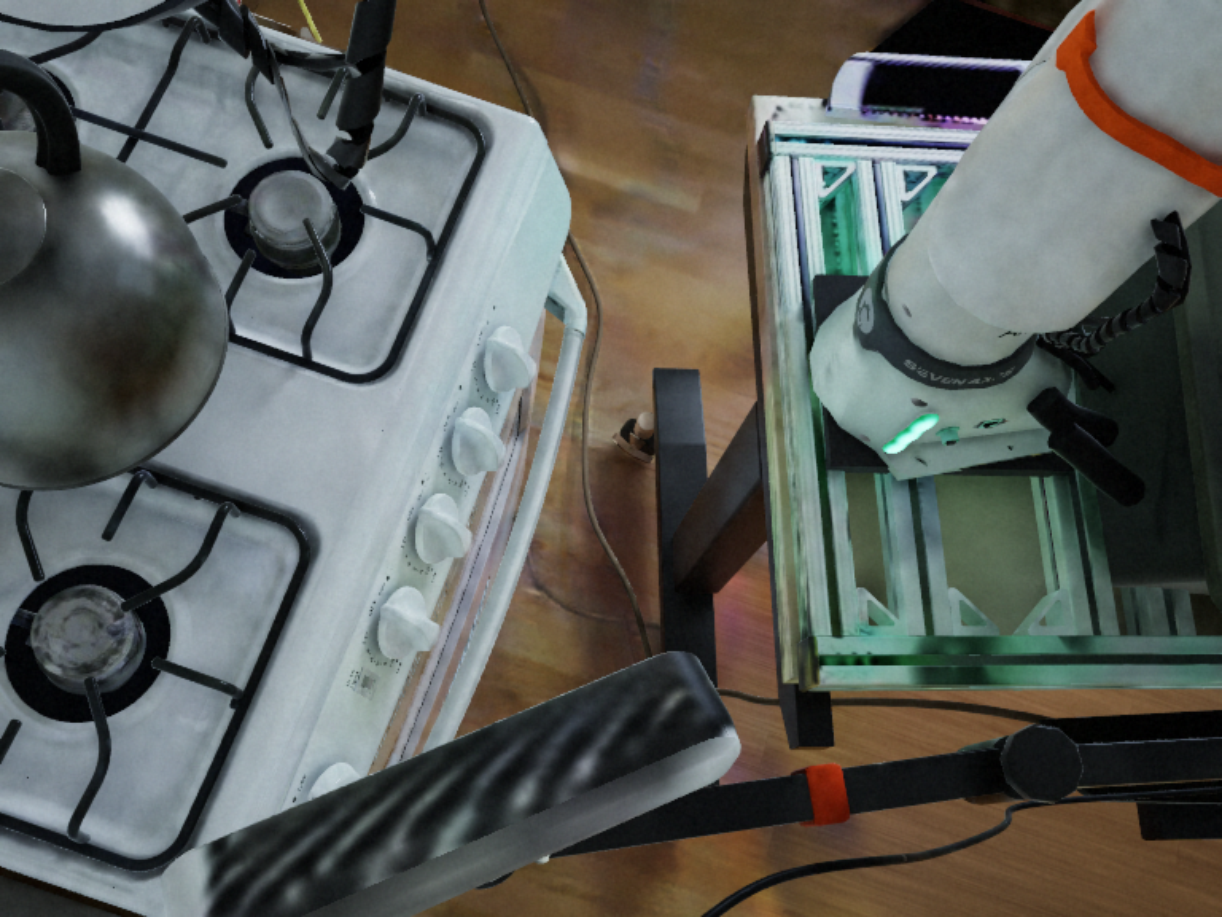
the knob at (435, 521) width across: 3.4 centimeters
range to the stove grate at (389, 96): 86.6 centimeters
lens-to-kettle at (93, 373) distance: 58.7 centimeters
